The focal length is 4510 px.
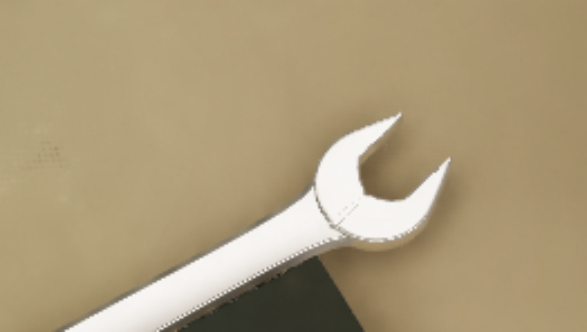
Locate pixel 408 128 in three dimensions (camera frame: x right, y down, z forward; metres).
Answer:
(0.027, -0.009, 1.065)

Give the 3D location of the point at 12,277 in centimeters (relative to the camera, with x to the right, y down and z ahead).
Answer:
(-6.5, 2.6, 104.9)

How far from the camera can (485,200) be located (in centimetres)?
106.0

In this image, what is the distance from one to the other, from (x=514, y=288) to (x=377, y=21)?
74 millimetres

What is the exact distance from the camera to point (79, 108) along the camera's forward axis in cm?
106.4

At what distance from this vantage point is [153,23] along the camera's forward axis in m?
1.072

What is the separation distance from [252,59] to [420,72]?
1.57 inches

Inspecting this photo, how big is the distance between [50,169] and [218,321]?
6.5cm

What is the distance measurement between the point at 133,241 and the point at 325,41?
0.223 ft

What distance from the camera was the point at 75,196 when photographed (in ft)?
3.465

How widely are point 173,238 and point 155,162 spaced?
19 mm

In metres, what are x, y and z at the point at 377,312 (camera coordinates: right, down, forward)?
(0.020, 0.034, 1.049)

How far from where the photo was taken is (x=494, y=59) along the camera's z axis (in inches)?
42.20

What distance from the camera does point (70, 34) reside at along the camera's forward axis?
1070 mm

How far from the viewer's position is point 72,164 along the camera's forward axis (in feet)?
3.474

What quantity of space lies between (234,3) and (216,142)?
3.6 cm

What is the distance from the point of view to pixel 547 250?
3.464 ft

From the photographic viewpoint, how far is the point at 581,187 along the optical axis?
1.062 meters
